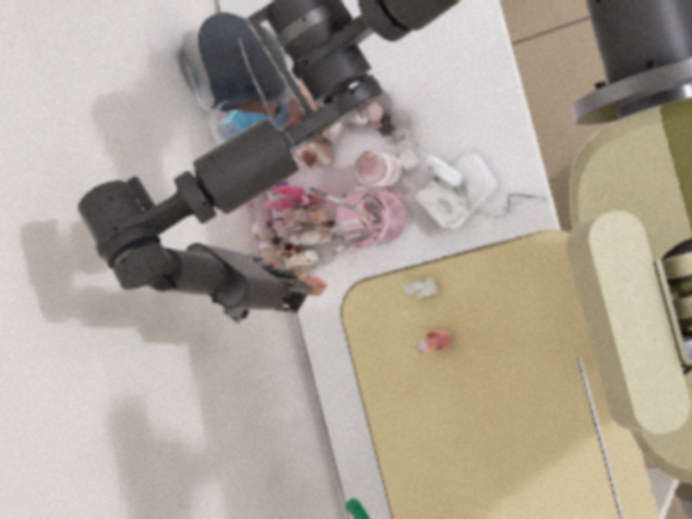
Which of the spot at x=617, y=199 and the white electronic box at pixel x=437, y=206 is the camera farther from? That's the white electronic box at pixel x=437, y=206.
Which of the spot at x=4, y=238 and the spot at x=482, y=114 is the camera farther from? That's the spot at x=482, y=114.
Which of the spot at x=498, y=473 and the spot at x=613, y=67 is the camera farther from? That's the spot at x=498, y=473.
Which of the spot at x=393, y=458 and the spot at x=399, y=45 is the camera farther from? That's the spot at x=399, y=45.
How far is the spot at x=399, y=45 located from the white electronic box at pixel x=437, y=206? No need to be exact. About 0.3 metres apart.
